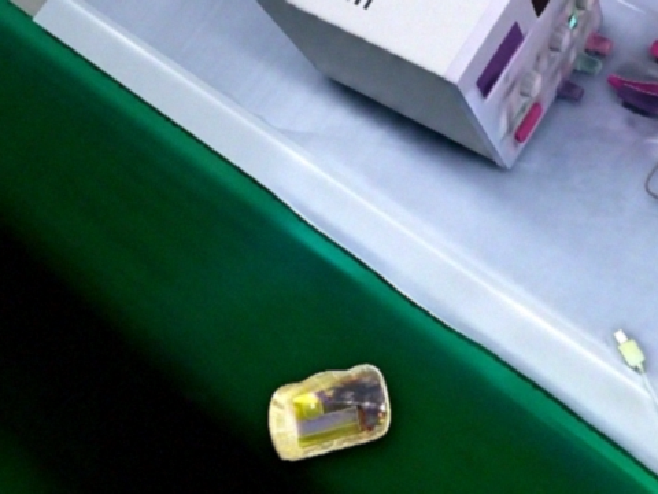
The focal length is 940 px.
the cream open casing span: 4 in.
